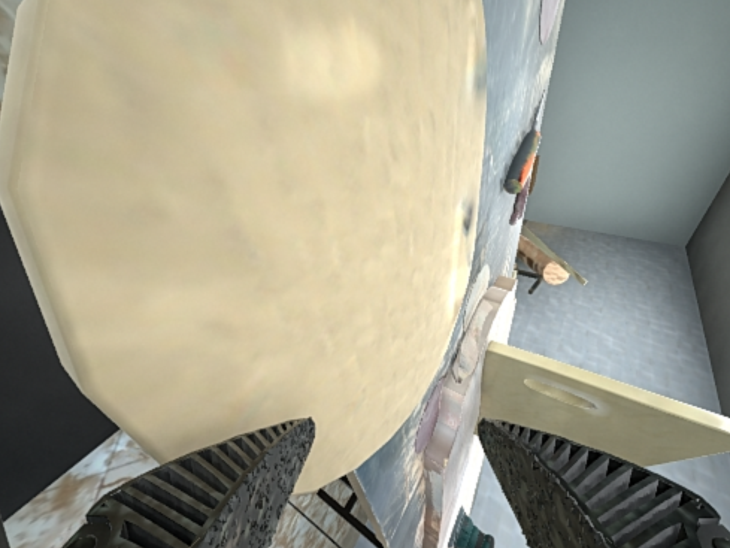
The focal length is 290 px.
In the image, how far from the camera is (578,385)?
0.397m

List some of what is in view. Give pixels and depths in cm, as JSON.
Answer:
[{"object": "teal orbital hand sander", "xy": [468, 536], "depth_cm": 92.4}, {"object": "purple sanding disc", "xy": [435, 400], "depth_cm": 43.7}, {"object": "whitish sanding disc", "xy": [470, 303], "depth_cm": 46.2}, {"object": "pale pinkish sanding disc", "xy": [547, 21], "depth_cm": 38.7}]

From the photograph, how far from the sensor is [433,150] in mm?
177

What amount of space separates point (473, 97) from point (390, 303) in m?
0.162

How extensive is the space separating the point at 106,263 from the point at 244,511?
0.201 ft

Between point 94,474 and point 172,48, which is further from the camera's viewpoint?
point 94,474

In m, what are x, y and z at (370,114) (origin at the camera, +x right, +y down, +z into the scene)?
(0.004, -0.068, 0.124)

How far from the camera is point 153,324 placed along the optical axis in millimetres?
81

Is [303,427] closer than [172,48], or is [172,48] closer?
[172,48]

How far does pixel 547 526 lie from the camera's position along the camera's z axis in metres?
0.063

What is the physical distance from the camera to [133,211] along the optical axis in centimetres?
7.1

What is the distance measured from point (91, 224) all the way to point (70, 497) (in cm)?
154.7

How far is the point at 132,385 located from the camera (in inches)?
3.22

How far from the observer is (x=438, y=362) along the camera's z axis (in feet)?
1.037

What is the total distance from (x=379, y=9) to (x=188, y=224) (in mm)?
108

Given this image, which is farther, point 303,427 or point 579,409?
point 579,409

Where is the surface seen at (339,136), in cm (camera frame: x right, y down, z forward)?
(-0.8, -5.3, 11.3)

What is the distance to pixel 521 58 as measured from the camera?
1.134 feet
